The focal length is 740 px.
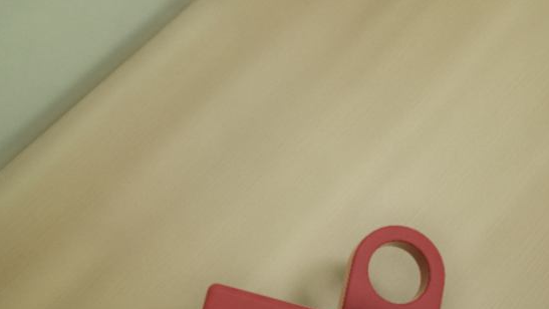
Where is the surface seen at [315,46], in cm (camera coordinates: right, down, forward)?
(1.1, -2.9, 20.0)

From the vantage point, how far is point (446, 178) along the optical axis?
0.193 m

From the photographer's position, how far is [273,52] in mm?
198

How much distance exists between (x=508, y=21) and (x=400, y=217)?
6.6cm

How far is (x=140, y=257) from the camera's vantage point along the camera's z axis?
179mm

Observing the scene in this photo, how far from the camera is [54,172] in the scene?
183mm

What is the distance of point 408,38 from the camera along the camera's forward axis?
204 mm

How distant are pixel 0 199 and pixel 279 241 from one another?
0.225 ft

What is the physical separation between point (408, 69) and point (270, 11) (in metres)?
0.041

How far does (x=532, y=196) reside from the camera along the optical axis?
19.4cm

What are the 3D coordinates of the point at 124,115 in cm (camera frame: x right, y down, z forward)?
(-3.8, -1.0, 18.9)

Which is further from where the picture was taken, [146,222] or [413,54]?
[413,54]

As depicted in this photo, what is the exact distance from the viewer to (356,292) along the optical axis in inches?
5.82

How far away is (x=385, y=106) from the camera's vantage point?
0.647ft

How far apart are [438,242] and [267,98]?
57 mm

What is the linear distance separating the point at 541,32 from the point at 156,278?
12.5cm

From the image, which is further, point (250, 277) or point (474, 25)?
point (474, 25)

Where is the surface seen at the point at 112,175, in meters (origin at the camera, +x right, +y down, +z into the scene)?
(-0.040, 0.005, 0.184)

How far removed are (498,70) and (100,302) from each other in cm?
12.1

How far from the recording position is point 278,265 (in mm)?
182

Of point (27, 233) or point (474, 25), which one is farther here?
point (474, 25)
